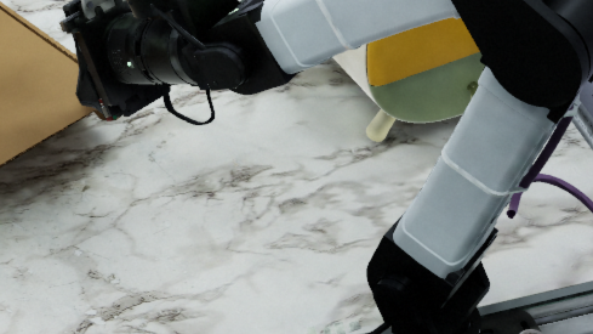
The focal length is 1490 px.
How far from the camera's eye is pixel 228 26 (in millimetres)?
1049

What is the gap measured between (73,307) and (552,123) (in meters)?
0.466

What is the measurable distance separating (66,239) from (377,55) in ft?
1.019

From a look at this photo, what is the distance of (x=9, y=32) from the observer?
1.381 m

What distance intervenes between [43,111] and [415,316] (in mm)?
404

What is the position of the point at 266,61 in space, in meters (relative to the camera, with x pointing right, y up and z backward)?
(-0.021, 0.074, -1.047)

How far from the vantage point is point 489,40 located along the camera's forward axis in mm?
905

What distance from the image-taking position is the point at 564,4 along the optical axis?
88.9cm

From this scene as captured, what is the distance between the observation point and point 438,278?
3.525ft

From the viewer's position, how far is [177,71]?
3.648ft

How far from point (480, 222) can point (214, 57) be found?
219 millimetres

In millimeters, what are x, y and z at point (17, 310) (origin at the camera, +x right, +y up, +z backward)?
(-228, -117, -1218)

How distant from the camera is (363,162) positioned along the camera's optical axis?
137.1 centimetres

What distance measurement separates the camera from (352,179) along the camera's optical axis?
4.441ft

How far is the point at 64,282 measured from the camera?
1.243 metres

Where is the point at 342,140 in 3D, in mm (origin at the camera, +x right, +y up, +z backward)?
(43, 25, -1391)
